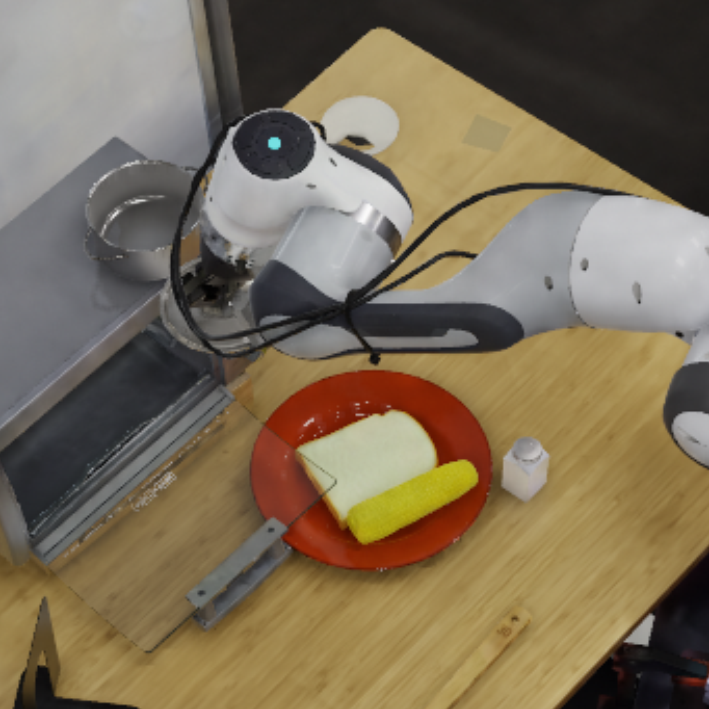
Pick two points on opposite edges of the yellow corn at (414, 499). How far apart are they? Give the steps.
Real size ≈ 14.7 cm
Opposite edges: (350, 530), (475, 471)
Apparent size = √((475 - 350)² + (530 - 471)²) = 138 px
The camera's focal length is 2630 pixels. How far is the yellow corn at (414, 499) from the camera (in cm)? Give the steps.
Depth = focal length · real size / apparent size = 2630 · 14.7 / 138 = 280.2 cm
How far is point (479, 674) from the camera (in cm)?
266.8
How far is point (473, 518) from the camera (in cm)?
275.4
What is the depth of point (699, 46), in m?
4.22
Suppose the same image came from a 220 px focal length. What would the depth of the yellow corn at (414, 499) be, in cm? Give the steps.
Depth = focal length · real size / apparent size = 220 · 14.7 / 138 = 23.4 cm
